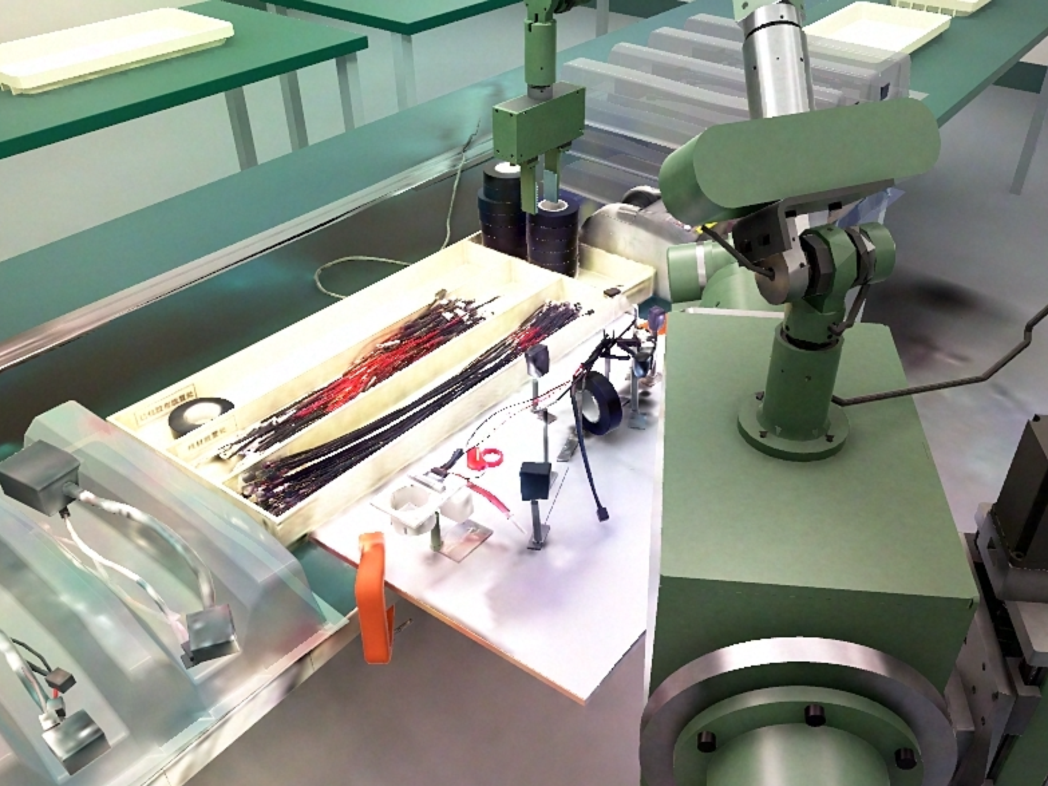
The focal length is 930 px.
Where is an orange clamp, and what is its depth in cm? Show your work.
Location: (372, 613)
Endpoints: (373, 531), (391, 654)
Apparent span = √((391 − 373)² + (654 − 531)²) = 124 px
Physical span ≈ 13.0 cm
Depth = focal length × physical span / apparent span = 930 × 13.0 / 124 = 97.5 cm
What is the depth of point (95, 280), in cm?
182.7
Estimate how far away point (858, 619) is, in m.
0.48
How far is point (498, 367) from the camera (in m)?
1.25
